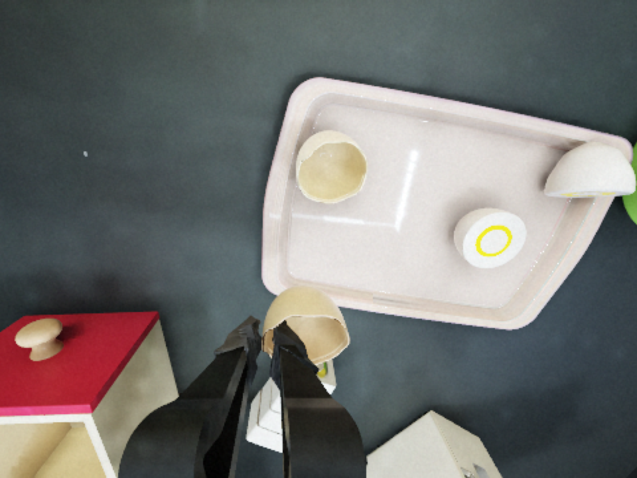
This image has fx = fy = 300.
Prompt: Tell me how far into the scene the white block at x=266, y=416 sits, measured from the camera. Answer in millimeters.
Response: approximately 239 mm

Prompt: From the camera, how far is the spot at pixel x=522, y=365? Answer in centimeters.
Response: approximately 28.8 cm

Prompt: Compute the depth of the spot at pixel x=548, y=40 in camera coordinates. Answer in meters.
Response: approximately 0.182 m

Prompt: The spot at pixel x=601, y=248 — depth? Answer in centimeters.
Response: approximately 24.3 cm

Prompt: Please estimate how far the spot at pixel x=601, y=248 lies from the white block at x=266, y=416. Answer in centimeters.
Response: approximately 28.7 cm

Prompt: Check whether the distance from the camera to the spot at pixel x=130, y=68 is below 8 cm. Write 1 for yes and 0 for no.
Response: 0

